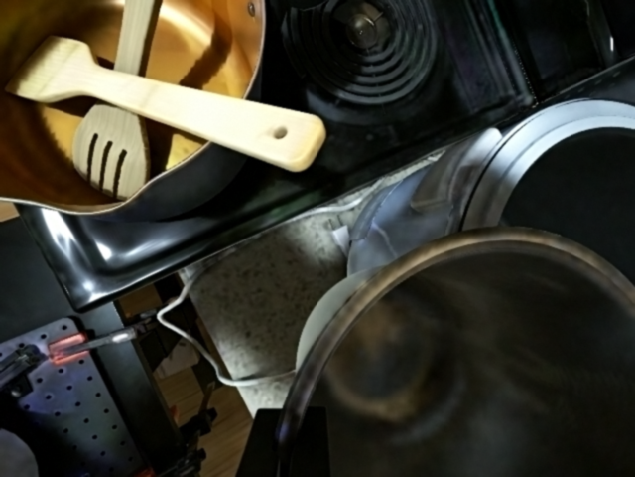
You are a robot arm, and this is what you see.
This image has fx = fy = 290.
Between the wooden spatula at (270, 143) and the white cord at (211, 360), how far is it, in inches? about 14.0 inches
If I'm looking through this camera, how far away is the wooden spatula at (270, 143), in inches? about 5.2 inches
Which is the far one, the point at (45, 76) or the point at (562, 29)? the point at (562, 29)
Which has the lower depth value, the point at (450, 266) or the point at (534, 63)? the point at (450, 266)
